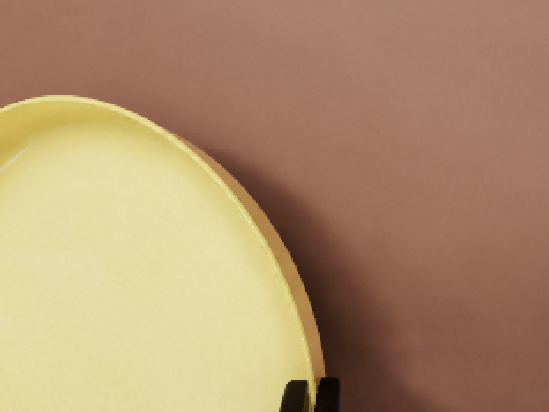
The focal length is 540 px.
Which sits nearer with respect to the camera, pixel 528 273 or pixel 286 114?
pixel 528 273

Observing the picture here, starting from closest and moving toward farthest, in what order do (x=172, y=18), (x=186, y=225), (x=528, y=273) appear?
(x=528, y=273) < (x=186, y=225) < (x=172, y=18)

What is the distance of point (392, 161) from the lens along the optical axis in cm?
17.5

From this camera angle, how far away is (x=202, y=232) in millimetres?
177

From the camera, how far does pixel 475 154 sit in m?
0.161

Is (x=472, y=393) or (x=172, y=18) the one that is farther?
(x=172, y=18)

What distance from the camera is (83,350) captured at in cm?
21.1

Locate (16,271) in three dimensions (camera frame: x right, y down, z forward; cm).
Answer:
(-9.9, 2.5, 22.4)

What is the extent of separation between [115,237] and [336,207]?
0.255ft

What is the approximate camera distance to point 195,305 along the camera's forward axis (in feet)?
0.597

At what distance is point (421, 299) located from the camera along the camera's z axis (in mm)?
176

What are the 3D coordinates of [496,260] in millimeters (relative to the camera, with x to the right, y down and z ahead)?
(70, 17, 162)

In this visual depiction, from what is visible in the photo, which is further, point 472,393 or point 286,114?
point 286,114

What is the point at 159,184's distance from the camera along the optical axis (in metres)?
0.184

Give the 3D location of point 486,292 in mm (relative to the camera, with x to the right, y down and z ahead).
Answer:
(68, 28, 165)

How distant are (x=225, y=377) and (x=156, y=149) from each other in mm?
78

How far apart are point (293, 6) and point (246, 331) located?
11.0 cm

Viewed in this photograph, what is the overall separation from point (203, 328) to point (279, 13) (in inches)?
4.34

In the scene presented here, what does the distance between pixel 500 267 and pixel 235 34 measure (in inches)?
4.85

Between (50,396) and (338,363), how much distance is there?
11.4 centimetres

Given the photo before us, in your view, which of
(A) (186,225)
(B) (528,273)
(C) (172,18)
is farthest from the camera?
(C) (172,18)

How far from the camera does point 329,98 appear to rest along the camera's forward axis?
183 millimetres

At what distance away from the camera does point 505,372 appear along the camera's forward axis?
16.5 centimetres
